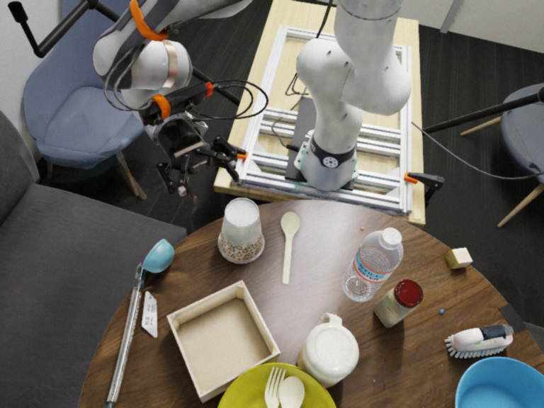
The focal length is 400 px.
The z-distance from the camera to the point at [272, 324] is 69 cm.
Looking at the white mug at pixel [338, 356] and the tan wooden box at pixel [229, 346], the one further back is the tan wooden box.
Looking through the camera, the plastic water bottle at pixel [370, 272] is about 61 cm away.
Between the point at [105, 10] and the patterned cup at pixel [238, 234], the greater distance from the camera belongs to the point at [105, 10].
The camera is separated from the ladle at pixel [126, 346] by 62 cm.
